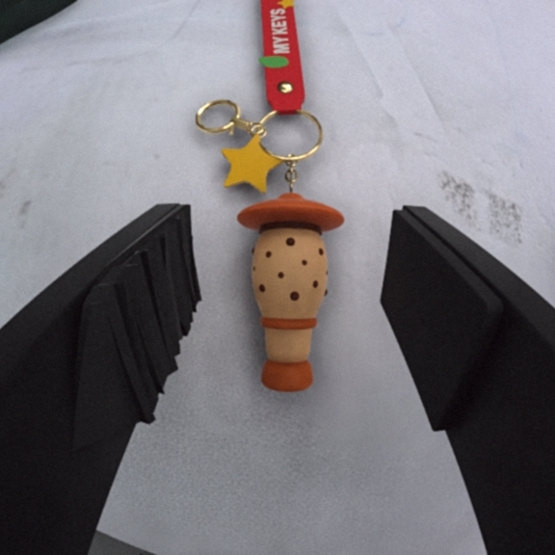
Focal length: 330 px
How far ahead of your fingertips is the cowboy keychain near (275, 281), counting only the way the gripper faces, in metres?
0.014 metres.
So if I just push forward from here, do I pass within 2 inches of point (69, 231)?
No.
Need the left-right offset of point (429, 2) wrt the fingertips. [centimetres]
Right: 9.6 centimetres.
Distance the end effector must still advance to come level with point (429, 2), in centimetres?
14.5 centimetres.
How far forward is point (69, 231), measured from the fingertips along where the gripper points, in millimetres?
53 millimetres.
